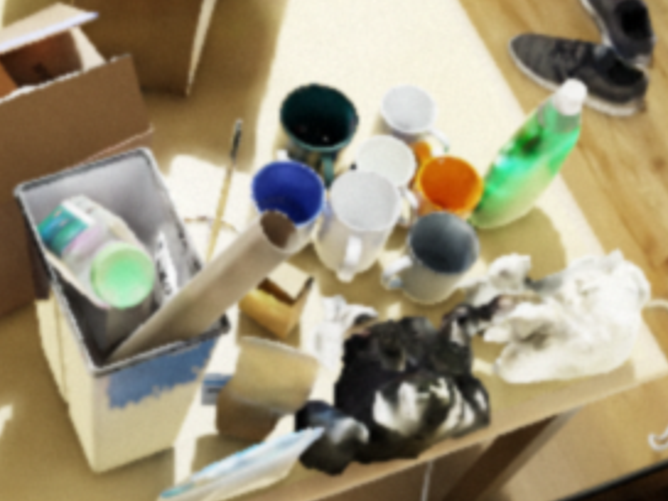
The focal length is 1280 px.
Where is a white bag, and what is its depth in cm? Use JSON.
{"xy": [600, 330], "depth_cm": 148.0}
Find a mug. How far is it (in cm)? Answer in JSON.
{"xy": [453, 254], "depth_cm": 165.3}
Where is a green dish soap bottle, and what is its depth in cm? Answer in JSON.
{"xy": [521, 182], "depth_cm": 158.7}
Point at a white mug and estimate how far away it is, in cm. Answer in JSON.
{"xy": [408, 114], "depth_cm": 173.8}
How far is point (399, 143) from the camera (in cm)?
164.2
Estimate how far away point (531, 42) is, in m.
2.758
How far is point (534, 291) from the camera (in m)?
1.594
